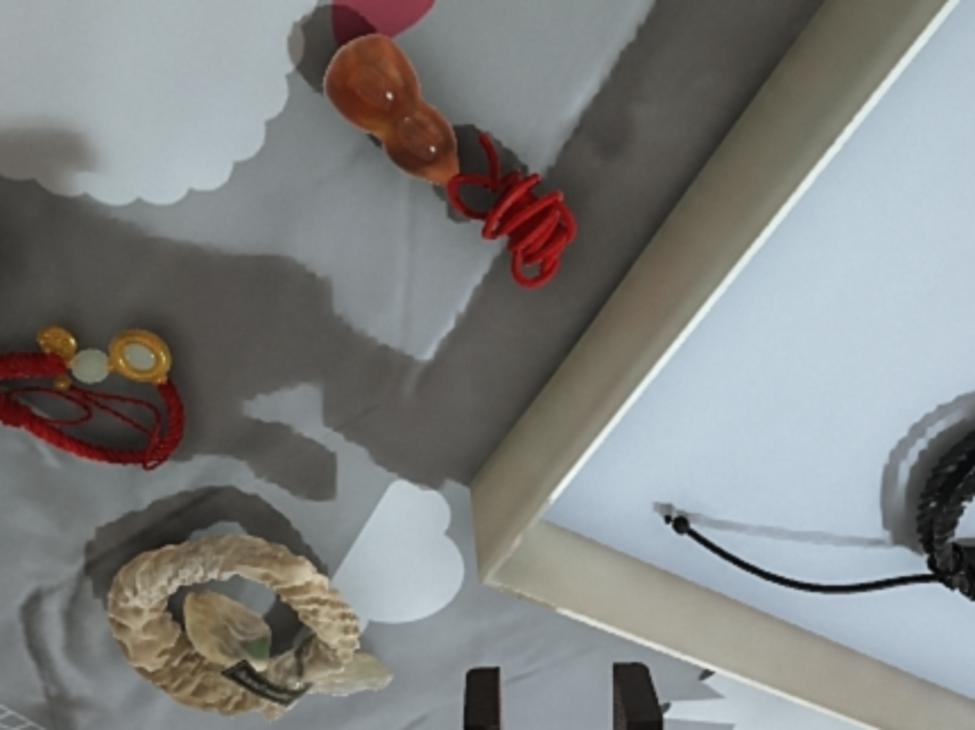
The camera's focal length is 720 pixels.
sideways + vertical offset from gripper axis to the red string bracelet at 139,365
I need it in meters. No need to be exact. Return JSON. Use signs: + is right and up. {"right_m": -0.10, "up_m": 0.07}
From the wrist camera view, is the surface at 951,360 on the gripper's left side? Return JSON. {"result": false}
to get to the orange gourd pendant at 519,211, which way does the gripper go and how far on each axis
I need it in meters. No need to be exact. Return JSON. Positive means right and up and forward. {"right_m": -0.01, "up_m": 0.11, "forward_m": 0.02}
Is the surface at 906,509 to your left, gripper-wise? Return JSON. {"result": false}
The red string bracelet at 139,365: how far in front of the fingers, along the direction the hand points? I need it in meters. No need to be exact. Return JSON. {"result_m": 0.03}
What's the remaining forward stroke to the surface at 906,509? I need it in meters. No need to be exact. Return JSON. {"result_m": 0.06}
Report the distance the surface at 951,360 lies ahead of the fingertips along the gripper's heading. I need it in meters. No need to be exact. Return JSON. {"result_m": 0.05}
